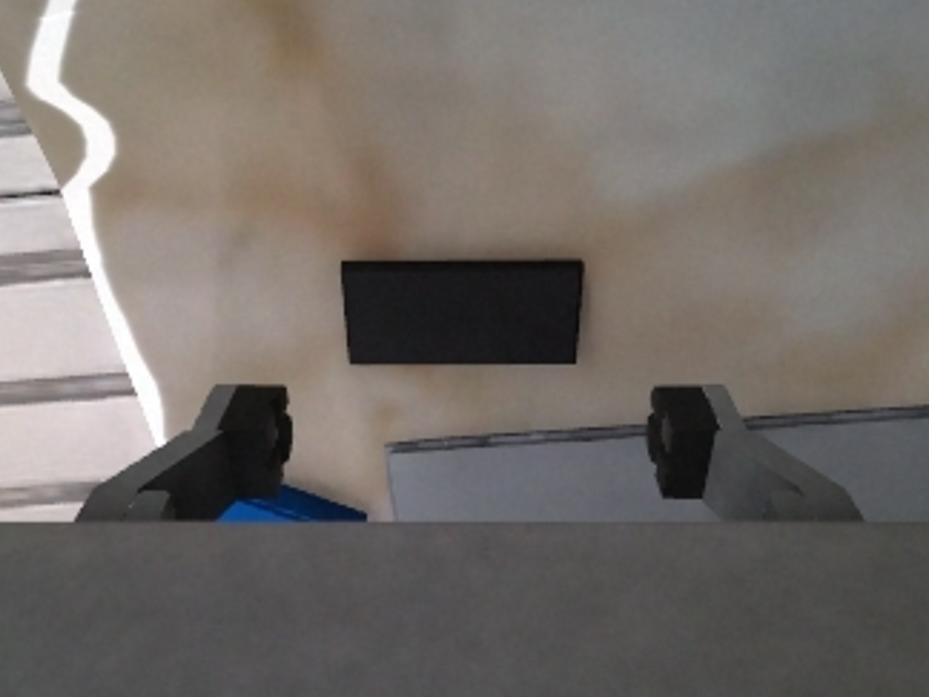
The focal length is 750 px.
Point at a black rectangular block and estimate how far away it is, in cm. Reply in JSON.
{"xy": [483, 319], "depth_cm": 20.3}
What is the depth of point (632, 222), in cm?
19.5
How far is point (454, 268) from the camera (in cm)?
19.8
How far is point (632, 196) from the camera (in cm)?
19.2
